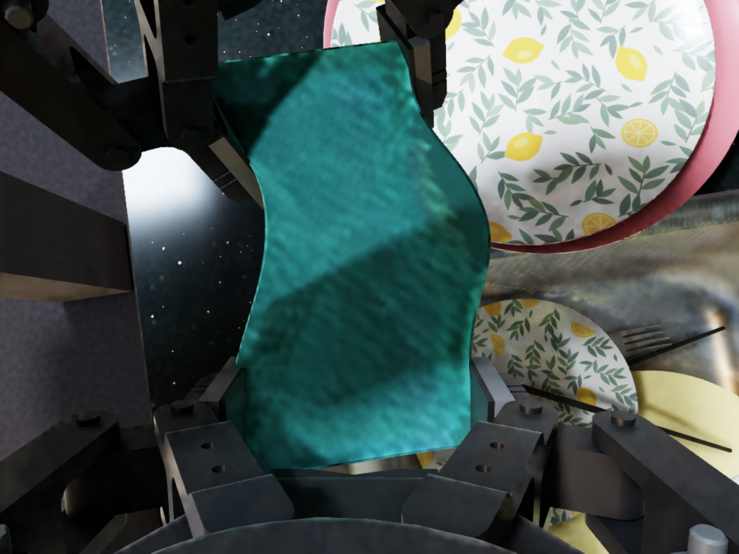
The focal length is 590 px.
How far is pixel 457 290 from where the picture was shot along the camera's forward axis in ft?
0.54

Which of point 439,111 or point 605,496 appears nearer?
point 605,496

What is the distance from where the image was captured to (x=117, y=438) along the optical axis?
0.12 meters

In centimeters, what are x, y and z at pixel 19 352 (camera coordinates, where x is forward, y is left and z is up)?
(115.8, 68.9, -14.9)

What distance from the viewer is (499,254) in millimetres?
353

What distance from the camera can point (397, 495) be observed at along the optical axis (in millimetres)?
98

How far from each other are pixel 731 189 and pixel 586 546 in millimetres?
342

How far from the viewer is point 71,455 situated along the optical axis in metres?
0.11

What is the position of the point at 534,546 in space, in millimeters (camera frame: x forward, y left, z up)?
(85, -24, -39)

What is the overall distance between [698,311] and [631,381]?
0.10m

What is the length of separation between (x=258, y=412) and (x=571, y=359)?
42.7cm

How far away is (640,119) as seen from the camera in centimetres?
31.1

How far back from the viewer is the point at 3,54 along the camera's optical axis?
11.9 cm

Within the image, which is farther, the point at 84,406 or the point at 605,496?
the point at 84,406

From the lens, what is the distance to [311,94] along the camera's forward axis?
0.17 m

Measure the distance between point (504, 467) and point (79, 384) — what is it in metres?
1.22

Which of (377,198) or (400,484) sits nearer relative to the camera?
(400,484)

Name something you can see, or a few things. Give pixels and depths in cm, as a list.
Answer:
- green wavy sponge (386, 328): 16.5 cm
- dark chopstick (584, 407): 51.1 cm
- fork (620, 344): 54.3 cm
